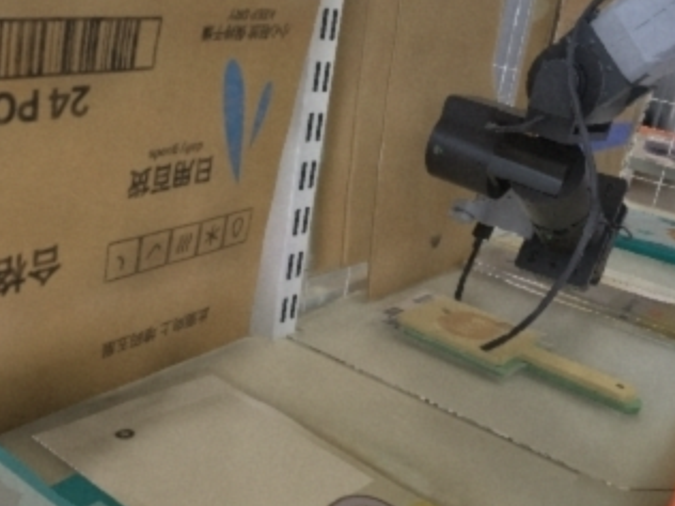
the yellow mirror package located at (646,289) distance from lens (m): 0.686
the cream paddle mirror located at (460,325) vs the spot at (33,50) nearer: spot at (33,50)
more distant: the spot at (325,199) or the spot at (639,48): spot at (325,199)
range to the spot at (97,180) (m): 0.375
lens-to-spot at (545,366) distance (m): 0.556
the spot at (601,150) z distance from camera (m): 1.114
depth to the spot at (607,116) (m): 0.548
